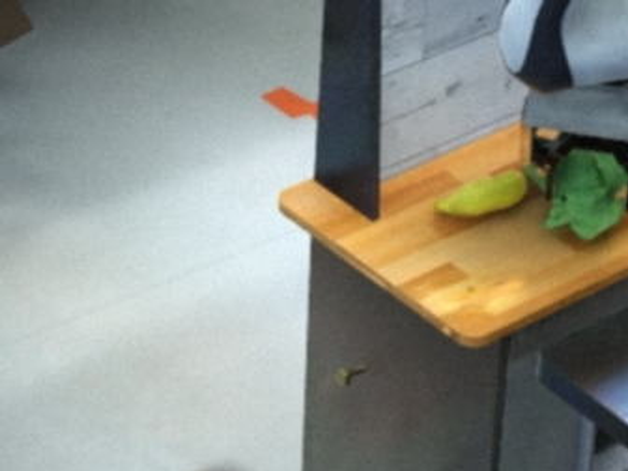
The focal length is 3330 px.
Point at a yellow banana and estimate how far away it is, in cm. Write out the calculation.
Location: (485, 202)
Endpoints: (435, 211), (527, 183)
Span in pixels = √((527 - 435)² + (211 - 183)²) = 96 px
Actual span ≈ 9.5 cm
Depth = focal length · actual span / span in pixels = 3330 · 9.5 / 96 = 329.5 cm
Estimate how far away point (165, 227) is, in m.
4.125
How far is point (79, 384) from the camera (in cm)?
385.5
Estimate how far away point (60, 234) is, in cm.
409.4
